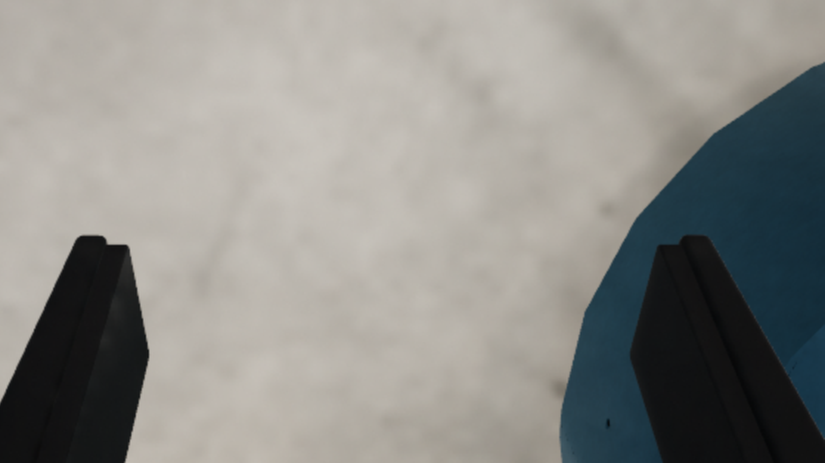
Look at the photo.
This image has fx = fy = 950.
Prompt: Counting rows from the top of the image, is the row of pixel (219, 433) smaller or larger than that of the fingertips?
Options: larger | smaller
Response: larger

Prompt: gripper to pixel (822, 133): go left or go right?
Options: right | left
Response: right

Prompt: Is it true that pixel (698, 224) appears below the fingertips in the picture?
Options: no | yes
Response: no

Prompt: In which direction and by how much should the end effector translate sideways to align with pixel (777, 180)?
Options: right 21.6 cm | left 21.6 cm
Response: right 21.6 cm

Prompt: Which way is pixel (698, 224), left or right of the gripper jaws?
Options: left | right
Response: right

